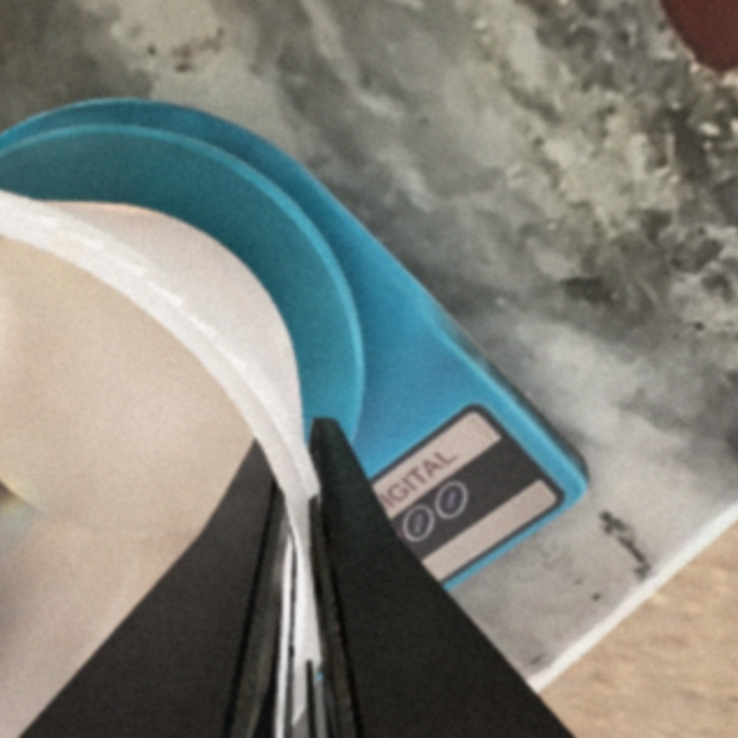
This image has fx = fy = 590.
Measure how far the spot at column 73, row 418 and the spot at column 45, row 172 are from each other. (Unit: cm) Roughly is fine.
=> 6 centimeters
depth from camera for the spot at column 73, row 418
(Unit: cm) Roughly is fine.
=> 14 centimeters
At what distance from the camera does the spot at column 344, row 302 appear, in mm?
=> 150 millimeters
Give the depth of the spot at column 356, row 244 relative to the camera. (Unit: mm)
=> 158 millimeters
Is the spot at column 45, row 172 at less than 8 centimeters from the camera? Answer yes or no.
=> no
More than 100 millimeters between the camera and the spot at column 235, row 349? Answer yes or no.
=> no
